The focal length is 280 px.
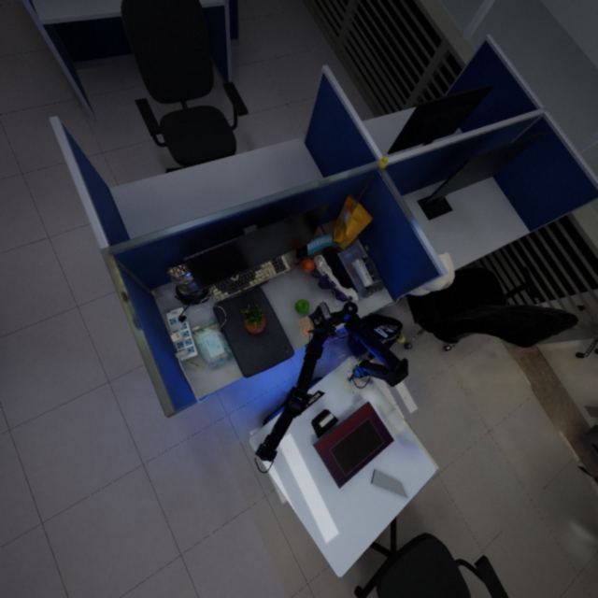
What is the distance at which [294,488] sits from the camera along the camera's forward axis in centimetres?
132.1

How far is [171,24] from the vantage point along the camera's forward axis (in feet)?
5.304

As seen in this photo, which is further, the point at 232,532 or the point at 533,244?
the point at 533,244

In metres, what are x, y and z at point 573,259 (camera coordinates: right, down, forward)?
(1.970, -0.285, 2.027)

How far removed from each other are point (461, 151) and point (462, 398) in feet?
6.254

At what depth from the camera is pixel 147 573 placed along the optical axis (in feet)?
5.623

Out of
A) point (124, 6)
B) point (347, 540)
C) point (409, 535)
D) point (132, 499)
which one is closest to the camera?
point (347, 540)

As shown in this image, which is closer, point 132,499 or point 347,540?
point 347,540

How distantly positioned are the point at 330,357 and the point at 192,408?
1084 mm

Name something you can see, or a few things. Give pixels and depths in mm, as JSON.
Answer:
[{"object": "office chair", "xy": [478, 296], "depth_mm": 2123}, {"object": "black monitor", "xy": [200, 263], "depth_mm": 1066}, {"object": "pineapple", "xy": [254, 323], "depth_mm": 1310}]

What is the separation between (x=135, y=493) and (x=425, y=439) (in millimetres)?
2099

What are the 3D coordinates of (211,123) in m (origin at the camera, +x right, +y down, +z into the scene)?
(-0.644, -1.292, 2.080)

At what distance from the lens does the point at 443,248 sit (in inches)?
72.93

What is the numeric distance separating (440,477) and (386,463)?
1144mm

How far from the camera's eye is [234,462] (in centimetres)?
195.4

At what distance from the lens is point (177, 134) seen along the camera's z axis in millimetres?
2005

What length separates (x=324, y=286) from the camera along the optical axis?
5.183 feet

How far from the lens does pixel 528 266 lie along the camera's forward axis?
91.33 inches
